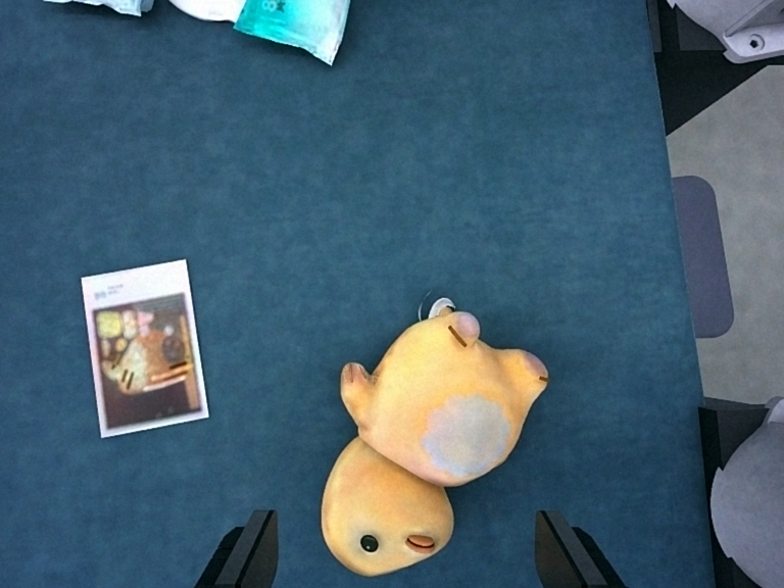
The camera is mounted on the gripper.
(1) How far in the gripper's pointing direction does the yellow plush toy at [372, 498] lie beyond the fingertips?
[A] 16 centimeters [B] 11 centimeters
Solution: [A] 16 centimeters
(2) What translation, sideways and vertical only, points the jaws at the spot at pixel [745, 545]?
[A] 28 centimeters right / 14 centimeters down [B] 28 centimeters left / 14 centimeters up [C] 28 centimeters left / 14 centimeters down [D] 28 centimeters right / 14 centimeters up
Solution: [A] 28 centimeters right / 14 centimeters down
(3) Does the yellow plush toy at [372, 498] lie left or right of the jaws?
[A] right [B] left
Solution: [B] left
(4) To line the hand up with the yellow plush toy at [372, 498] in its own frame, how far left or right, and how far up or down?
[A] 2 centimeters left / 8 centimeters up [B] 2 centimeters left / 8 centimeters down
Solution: [B] 2 centimeters left / 8 centimeters down
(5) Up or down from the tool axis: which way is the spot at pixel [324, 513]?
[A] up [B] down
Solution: [B] down
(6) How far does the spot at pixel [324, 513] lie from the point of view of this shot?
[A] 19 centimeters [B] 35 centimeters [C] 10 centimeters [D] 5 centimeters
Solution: [B] 35 centimeters
